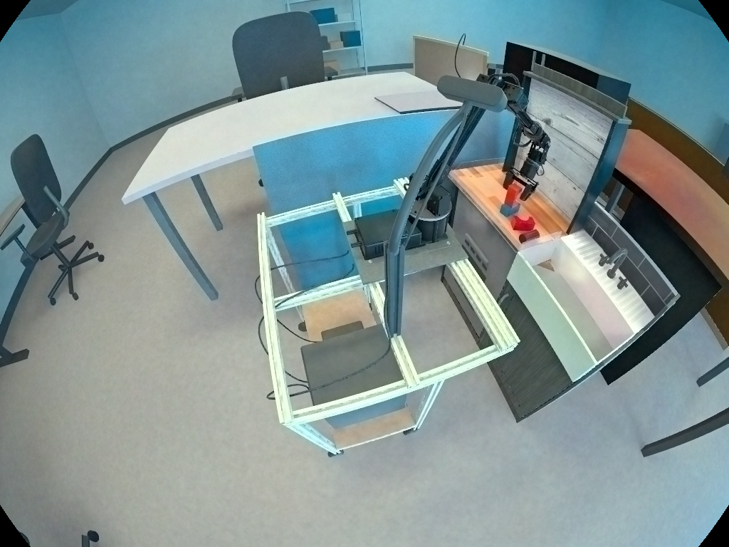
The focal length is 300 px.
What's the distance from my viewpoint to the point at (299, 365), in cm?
109.9 centimeters
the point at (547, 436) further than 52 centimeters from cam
yes
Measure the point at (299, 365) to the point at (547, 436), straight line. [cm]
98.4 centimeters
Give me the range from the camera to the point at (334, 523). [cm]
71.5 centimeters
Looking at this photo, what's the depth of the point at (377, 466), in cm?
83.8 centimeters
